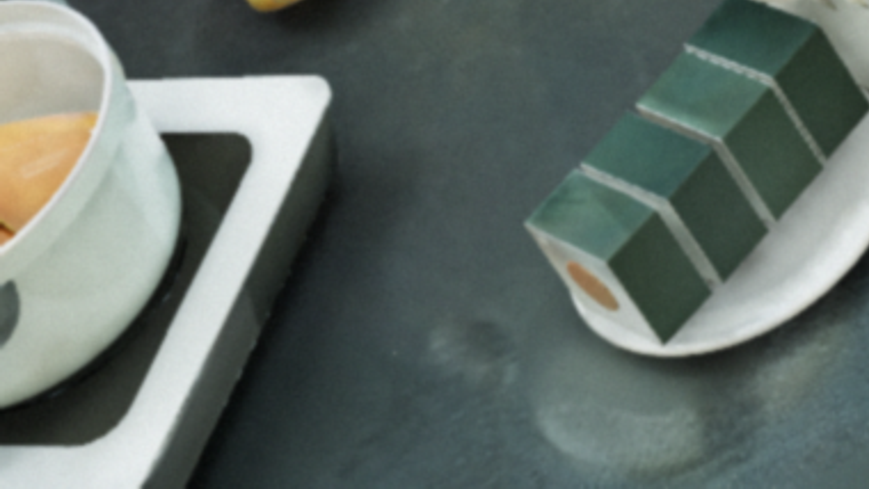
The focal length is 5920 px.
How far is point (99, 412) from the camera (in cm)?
163.0
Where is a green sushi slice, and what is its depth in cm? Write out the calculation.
Location: (838, 110)
Edges: (718, 8), (857, 123)
Apparent size = √((857 − 718)² + (123 − 8)²) = 180 px
Physical size ≈ 4.9 cm
Depth = focal length × physical size / apparent size = 5920 × 4.9 / 180 = 161.2 cm
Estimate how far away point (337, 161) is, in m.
1.698
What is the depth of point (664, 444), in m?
1.574
